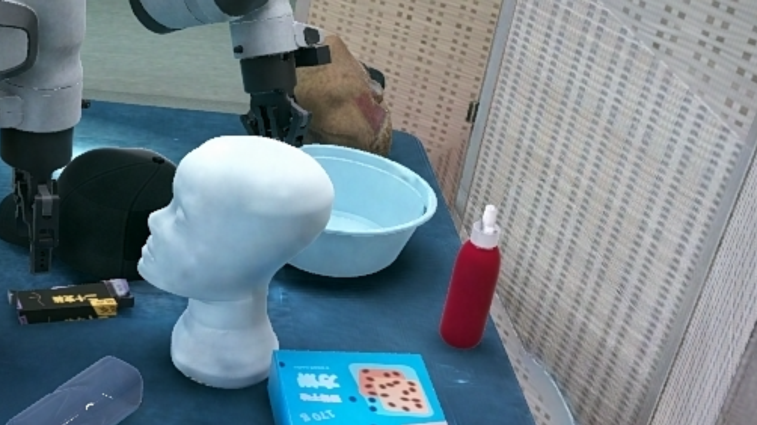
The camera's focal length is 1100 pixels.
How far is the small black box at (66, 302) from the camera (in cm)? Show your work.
True size ≈ 13.3 cm
Endpoints: (18, 307), (134, 296)
Size in the image = sqrt((134 - 18)^2 + (307 - 296)^2) = 117 px
Distance from the camera = focal length * true size / size in the image = 1100 * 13.3 / 117 = 125.0 cm
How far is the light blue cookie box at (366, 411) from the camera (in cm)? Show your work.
True size ≈ 17.8 cm
Endpoints: (271, 409), (442, 414)
Size in the image = sqrt((442 - 271)^2 + (414 - 409)^2) = 171 px
Distance from the camera = focal length * true size / size in the image = 1100 * 17.8 / 171 = 114.5 cm
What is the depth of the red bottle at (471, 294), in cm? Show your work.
True size ≈ 5.3 cm
Endpoints: (448, 289), (491, 300)
Size in the image = sqrt((491 - 448)^2 + (300 - 289)^2) = 44 px
Distance from the camera = focal length * true size / size in the image = 1100 * 5.3 / 44 = 132.5 cm
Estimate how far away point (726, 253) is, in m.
1.232
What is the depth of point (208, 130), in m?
1.796
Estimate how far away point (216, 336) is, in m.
1.203
